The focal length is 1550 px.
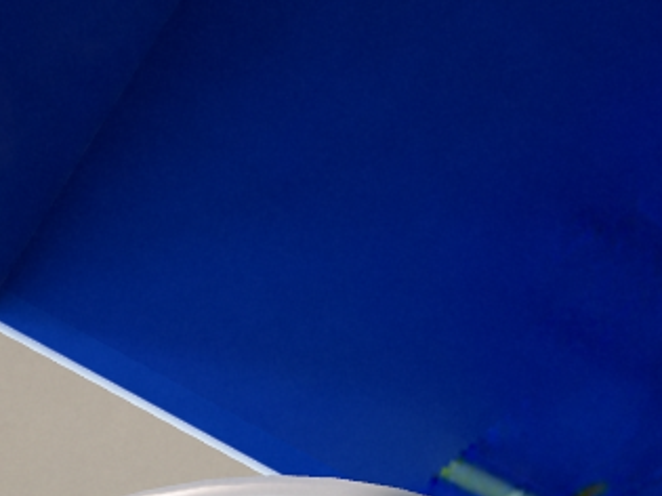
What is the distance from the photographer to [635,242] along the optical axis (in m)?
0.661

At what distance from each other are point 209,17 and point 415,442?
203 mm

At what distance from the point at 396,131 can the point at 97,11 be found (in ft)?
0.490

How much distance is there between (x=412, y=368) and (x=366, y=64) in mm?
136

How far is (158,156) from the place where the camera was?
652mm

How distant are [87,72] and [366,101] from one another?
129 mm

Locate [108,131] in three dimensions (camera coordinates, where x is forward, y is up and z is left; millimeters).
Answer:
(652, 49, 93)

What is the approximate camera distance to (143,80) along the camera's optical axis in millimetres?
660

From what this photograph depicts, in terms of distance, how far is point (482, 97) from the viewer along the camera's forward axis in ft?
2.209

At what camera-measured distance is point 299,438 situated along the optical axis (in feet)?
2.049

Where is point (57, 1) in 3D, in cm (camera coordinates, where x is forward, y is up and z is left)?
(53.5, 8.4, 9.3)

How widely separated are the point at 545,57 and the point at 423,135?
2.62 inches

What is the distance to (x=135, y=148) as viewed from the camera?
0.651 meters

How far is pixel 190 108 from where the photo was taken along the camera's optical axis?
659mm

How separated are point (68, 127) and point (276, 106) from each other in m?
0.097

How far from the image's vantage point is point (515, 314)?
0.647 meters

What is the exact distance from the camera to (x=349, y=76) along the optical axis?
67.1 cm

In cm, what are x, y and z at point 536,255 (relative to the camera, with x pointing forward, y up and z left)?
(65.5, -0.3, -8.7)
